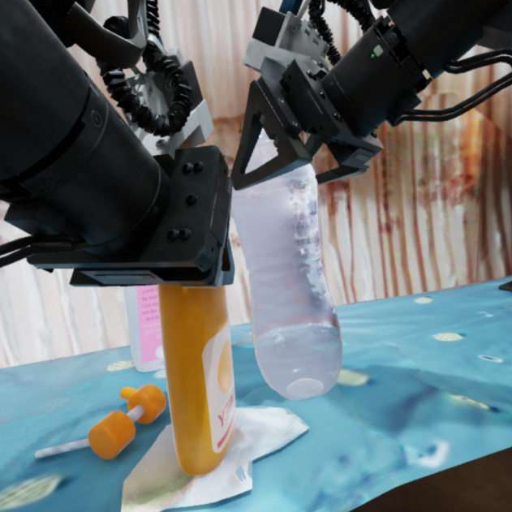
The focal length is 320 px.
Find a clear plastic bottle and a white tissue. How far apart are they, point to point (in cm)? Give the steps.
Clear plastic bottle: at (289, 260), depth: about 28.8 cm
White tissue: at (257, 433), depth: about 27.3 cm
Difference in the image plane: about 15.0 cm
Depth difference = 28.8 - 27.3 = 1.5 cm
Straight-line distance = sqrt(difference in the image plane^2 + depth difference^2) = sqrt(15.0^2 + 1.5^2) = 15.1 cm
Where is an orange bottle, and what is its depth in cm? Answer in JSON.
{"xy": [207, 429], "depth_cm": 22.5}
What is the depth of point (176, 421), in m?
0.223
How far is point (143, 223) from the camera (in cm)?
14.7
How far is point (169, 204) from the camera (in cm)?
15.8
